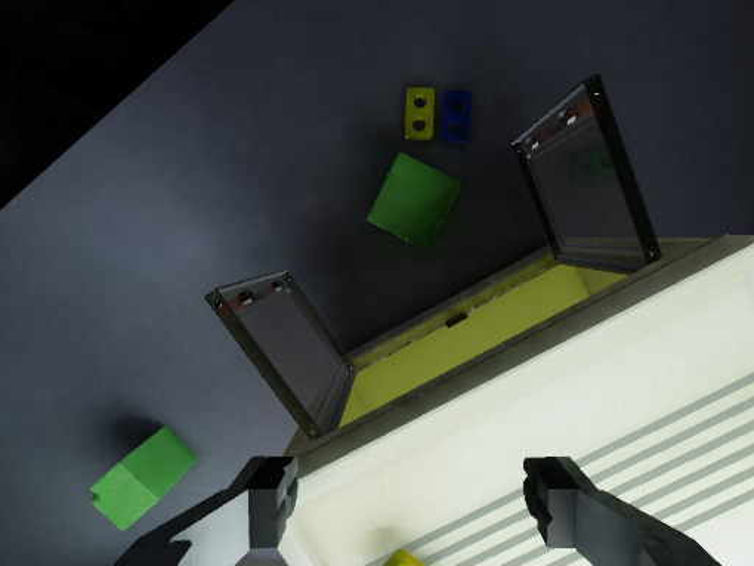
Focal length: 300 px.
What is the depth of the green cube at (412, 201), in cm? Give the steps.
True span ≈ 5.9 cm
Edge pixels: (396, 236), (430, 167)
Apparent span = sqrt((430 - 396)^2 + (236 - 167)^2) = 77 px
Distance = focal length * true span / apparent span = 300 * 5.9 / 77 = 23.0 cm
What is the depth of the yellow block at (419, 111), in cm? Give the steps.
True span ≈ 4.7 cm
Edge pixels: (419, 87), (419, 140)
Apparent span = 140 - 87 = 53 px
Distance = focal length * true span / apparent span = 300 * 4.7 / 53 = 26.6 cm
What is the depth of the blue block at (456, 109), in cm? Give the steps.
True span ≈ 4.7 cm
Edge pixels: (454, 143), (458, 90)
Apparent span = sqrt((458 - 454)^2 + (143 - 90)^2) = 53 px
Distance = focal length * true span / apparent span = 300 * 4.7 / 53 = 26.6 cm
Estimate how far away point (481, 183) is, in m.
0.29
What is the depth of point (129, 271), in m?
0.30
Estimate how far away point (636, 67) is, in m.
0.28
